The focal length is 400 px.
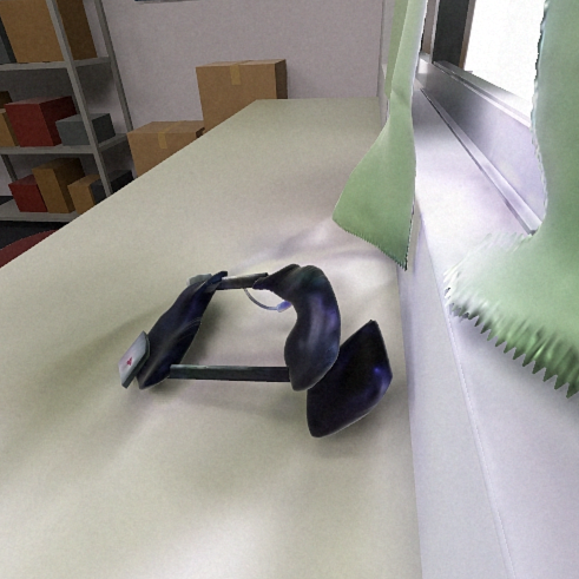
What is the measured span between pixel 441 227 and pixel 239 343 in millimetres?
237

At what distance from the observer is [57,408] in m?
0.372

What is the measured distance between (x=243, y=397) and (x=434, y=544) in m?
0.200

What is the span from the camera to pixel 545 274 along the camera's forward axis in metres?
0.240

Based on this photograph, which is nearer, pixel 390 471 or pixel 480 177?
pixel 390 471

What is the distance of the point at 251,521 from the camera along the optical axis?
0.907 feet

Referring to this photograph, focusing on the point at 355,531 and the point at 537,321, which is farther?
the point at 355,531

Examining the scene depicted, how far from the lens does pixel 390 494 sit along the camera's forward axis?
0.287m

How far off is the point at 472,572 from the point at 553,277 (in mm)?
167

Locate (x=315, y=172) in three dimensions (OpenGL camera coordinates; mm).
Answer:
(61, 274, -943)

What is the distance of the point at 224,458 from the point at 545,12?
0.359 metres

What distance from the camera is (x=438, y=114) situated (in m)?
0.706

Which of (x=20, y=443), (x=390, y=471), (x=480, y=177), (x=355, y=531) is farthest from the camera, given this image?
(x=480, y=177)

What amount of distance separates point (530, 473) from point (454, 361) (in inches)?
2.54

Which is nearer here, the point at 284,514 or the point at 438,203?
the point at 284,514

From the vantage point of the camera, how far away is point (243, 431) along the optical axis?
0.340 meters

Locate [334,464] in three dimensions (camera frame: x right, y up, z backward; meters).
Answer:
(0.035, -0.136, -0.310)

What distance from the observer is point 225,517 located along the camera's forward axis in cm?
28.0

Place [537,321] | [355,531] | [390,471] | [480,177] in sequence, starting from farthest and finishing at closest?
1. [480,177]
2. [390,471]
3. [355,531]
4. [537,321]

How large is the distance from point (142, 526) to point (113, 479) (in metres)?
0.049

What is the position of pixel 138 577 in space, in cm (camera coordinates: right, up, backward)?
(-9.5, -18.2, -25.1)

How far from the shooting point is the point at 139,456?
1.064 feet

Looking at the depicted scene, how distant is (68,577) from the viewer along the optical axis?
253 millimetres
